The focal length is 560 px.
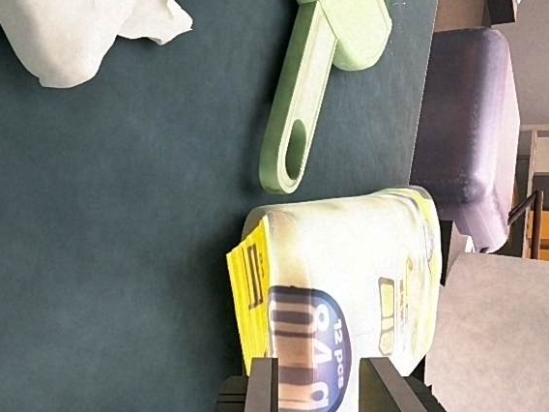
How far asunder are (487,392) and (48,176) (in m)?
0.334

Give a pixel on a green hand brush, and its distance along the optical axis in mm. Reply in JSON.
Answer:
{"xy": [348, 41], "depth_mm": 248}

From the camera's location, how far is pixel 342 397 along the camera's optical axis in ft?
0.675

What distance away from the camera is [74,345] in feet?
0.452

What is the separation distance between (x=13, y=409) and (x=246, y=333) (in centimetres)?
7.0

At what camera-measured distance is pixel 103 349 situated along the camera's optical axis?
146 millimetres

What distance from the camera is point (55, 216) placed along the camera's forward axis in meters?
0.132

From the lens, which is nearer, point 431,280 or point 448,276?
point 431,280

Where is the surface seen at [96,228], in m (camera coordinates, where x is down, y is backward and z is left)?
(0.006, -0.143, 0.046)

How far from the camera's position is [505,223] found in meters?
0.653

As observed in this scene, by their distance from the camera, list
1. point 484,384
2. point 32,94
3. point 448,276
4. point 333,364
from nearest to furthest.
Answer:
point 32,94 → point 333,364 → point 484,384 → point 448,276

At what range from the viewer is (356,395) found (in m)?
0.213

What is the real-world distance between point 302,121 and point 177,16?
73mm

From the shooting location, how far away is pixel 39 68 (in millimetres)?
115

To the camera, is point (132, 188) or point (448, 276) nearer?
point (132, 188)

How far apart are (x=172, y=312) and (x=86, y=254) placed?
0.040 m

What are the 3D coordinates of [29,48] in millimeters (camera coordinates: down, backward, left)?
(-32, -113, 50)

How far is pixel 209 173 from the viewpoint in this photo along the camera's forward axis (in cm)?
18.6
